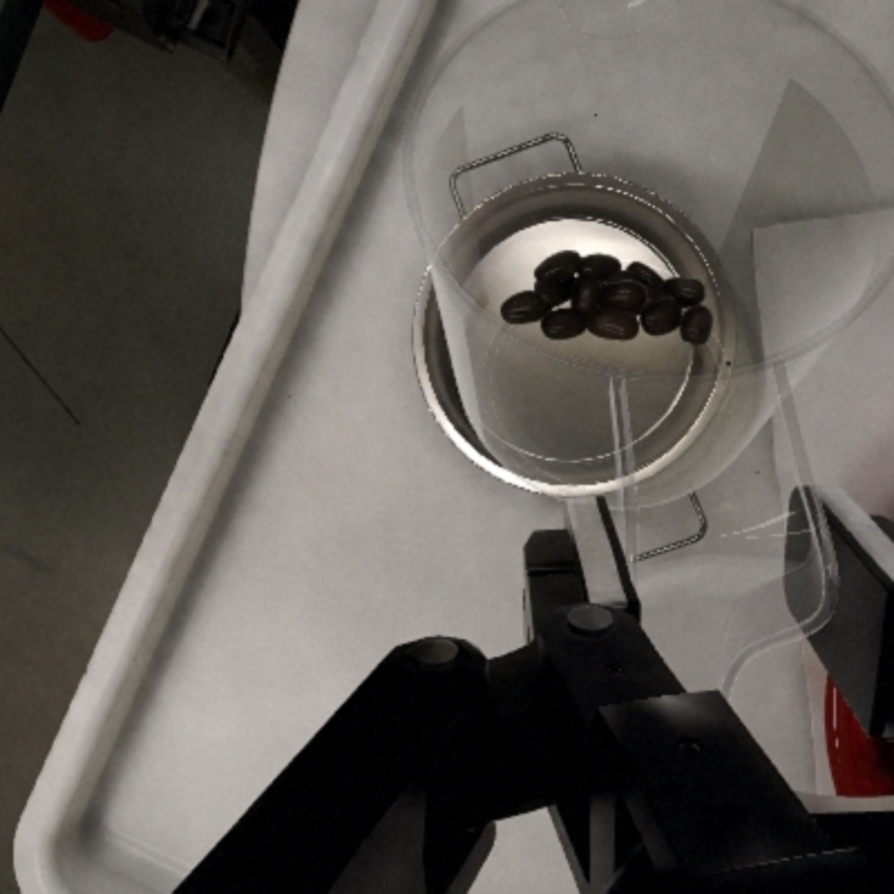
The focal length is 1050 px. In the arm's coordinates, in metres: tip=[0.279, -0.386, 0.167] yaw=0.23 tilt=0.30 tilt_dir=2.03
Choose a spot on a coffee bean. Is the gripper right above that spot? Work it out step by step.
Coffee bean: pixel (626, 325)
Spot straight below the gripper: (623, 475)
Offset right in the picture ≈ -0.003 m
Offset up in the picture ≈ 0.041 m
Picture right, in the arm's axes = (cos(yaw), sin(yaw)) = (cos(0.23), sin(0.23)) = (0.974, 0.228)
Picture up, in the arm's axes = (-sin(yaw), cos(yaw)) = (-0.228, 0.974)
Move = offset right * picture right + offset up * picture up = -0.003 * (0.974, 0.228) + 0.041 * (-0.228, 0.974) = (-0.012, 0.039) m
Goal = tip + move = (0.279, -0.386) + (-0.012, 0.039) = (0.267, -0.347) m
Length of the move = sqrt((-0.012)^2 + 0.039^2) = 0.041 m
Lined up (within 0.02 m)? 0.041 >= 0.02, so no
